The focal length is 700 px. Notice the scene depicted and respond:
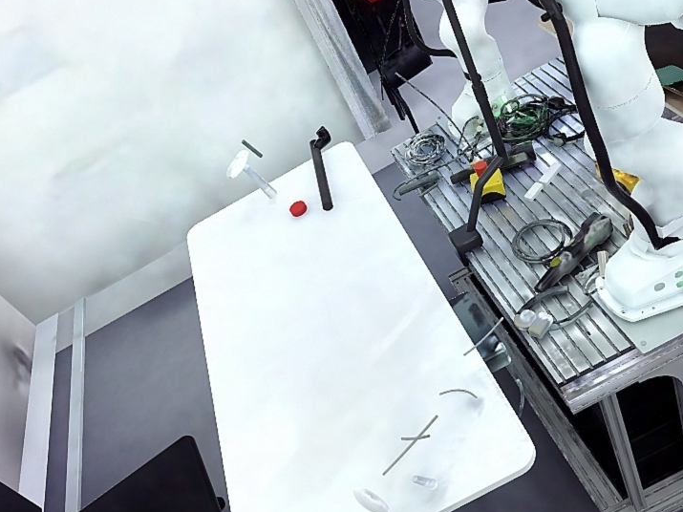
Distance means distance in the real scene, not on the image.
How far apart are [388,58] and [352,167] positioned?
152.6cm

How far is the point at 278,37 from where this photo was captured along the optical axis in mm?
3276

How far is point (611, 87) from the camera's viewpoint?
1.072 m

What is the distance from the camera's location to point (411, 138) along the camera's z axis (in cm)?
221.6

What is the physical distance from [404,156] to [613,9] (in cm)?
115.0

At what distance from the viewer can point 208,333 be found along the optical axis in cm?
185.1

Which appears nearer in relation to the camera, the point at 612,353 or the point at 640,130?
the point at 640,130

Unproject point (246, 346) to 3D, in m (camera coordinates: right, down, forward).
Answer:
(-0.237, 0.226, 1.756)

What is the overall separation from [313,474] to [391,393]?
0.227 m

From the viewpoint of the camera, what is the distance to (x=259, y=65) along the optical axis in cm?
332.9

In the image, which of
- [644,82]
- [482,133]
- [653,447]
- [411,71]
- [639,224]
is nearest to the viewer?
[644,82]

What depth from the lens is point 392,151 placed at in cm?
219.9

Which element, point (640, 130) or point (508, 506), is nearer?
point (640, 130)

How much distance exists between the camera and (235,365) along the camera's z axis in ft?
5.664

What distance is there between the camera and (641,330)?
1408mm

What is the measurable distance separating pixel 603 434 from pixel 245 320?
1024mm

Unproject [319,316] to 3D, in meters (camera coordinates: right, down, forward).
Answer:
(-0.054, 0.148, 1.717)
